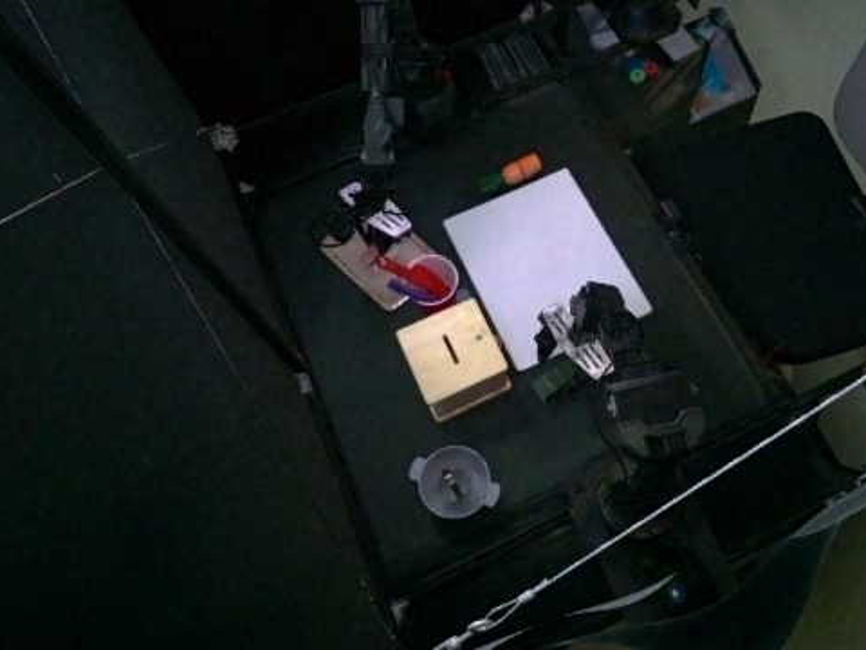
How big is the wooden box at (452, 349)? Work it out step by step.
Actual span ≈ 18.2 cm
Edge pixels: (436, 312), (478, 405)
Apparent span = sqrt((478 - 436)^2 + (405 - 312)^2) = 102 px
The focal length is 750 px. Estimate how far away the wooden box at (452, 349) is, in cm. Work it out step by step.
Distance = focal length * actual span / apparent span = 750 * 18.2 / 102 = 133.8 cm
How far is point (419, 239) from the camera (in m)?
1.479
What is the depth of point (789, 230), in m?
1.695
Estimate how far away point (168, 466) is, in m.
0.616
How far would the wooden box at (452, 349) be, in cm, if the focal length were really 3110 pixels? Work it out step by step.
Distance = focal length * actual span / apparent span = 3110 * 18.2 / 102 = 554.9 cm
